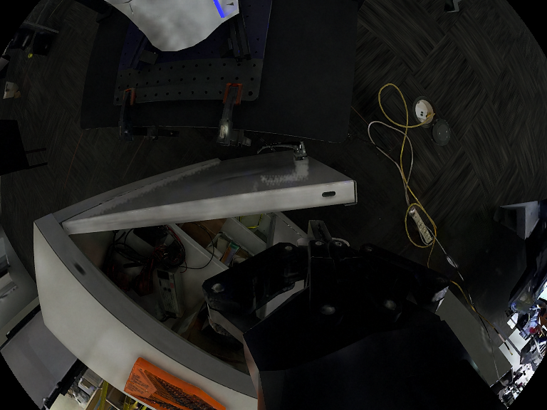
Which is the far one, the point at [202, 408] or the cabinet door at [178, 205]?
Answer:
the point at [202, 408]
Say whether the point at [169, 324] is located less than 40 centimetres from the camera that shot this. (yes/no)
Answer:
no
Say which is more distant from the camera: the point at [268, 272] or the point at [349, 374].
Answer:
the point at [268, 272]
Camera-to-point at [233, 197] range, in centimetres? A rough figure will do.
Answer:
~20 centimetres
